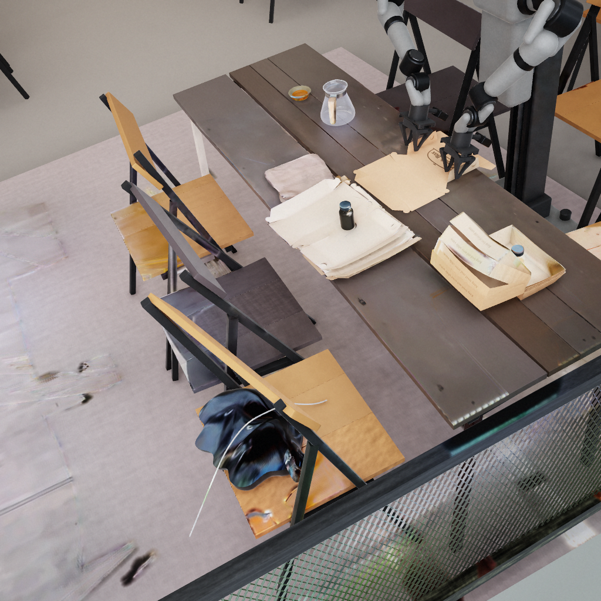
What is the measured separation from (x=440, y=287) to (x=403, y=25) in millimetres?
883

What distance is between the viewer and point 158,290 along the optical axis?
9.677ft

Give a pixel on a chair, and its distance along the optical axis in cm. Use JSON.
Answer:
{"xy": [216, 228], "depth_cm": 250.4}

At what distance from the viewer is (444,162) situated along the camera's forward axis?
2.097 meters

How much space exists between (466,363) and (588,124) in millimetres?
1464

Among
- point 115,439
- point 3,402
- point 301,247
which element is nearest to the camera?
point 301,247

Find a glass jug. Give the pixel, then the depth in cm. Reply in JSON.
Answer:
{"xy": [338, 105], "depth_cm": 236.3}

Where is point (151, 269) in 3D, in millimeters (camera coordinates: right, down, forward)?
(-501, -106, 2397)

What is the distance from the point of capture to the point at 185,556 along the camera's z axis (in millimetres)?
2101

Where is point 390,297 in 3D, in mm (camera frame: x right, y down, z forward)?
(227, -7, 1807)

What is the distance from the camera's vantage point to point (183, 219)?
256.7cm

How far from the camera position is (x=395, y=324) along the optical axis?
1740 millimetres

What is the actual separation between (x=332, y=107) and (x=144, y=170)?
654 mm

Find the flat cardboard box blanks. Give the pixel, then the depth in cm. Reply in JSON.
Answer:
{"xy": [335, 250], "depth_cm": 193.2}

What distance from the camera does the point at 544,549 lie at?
197.2 cm

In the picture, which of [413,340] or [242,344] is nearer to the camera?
[413,340]

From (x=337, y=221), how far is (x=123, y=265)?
1.384 metres

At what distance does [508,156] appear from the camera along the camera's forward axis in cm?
252.0

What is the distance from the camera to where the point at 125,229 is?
2575mm

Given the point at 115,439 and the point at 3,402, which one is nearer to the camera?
the point at 115,439
